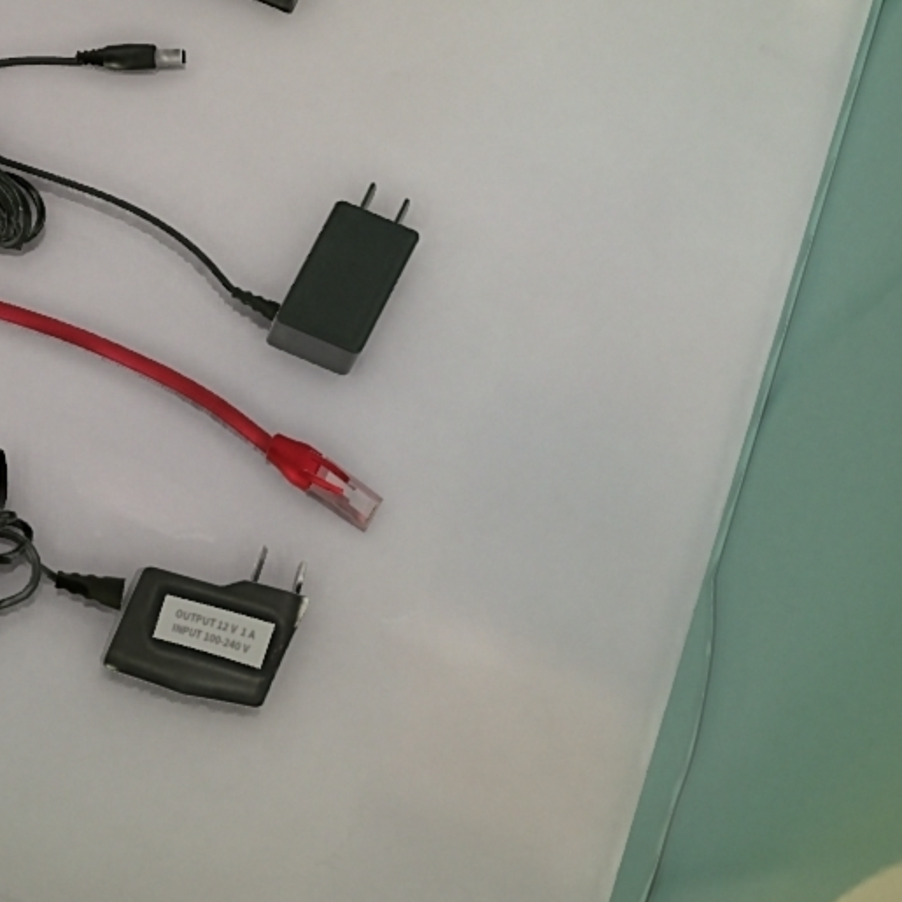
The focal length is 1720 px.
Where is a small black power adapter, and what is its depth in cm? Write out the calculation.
Position in the image: (349, 254)
Edge pixels: (283, 350), (357, 205)
Size in the image = √((357 − 283)² + (350 − 205)²) = 163 px
Actual size ≈ 5.3 cm
Depth = focal length × actual size ÷ size in the image = 1720 × 5.3 ÷ 163 = 55.9 cm
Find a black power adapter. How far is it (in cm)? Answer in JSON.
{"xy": [226, 633], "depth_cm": 51.8}
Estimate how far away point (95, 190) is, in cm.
56.4
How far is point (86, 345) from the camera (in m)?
0.557
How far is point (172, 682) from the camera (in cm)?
51.1
